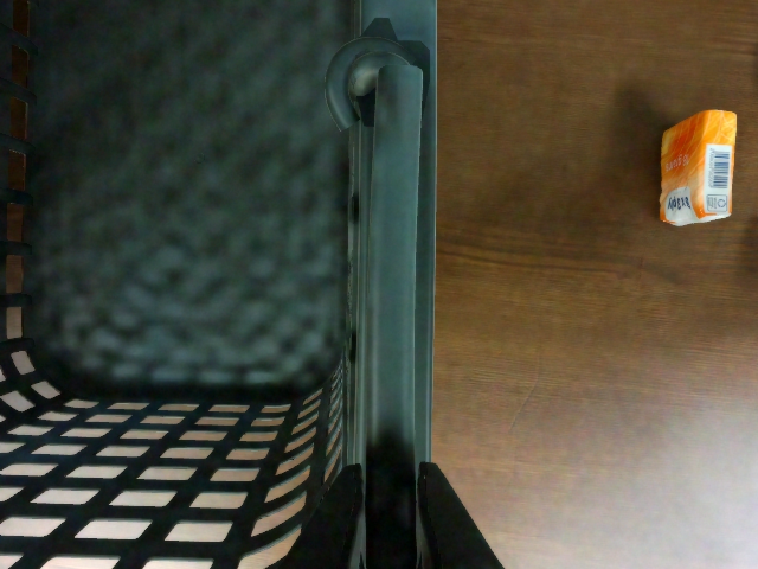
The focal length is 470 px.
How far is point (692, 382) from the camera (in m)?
0.371
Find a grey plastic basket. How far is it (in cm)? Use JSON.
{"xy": [158, 222], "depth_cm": 34.8}
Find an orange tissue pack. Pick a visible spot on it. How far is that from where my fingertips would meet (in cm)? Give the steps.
Where the fingertips would meet: at (390, 491), depth ≈ 9.5 cm
Orange tissue pack: at (702, 197), depth ≈ 32.0 cm
Ahead = object depth − fingertip depth = 32.0 − 9.5 = 22.5 cm
Right of the fingertips ≈ 21.9 cm
Down from the fingertips ≈ -10.2 cm
Distance = √(ahead² + right² + down²) = √(22.5² + 21.9² + (-10.2)²) = 33.0 cm
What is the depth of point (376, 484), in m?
0.089
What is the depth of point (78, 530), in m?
0.184
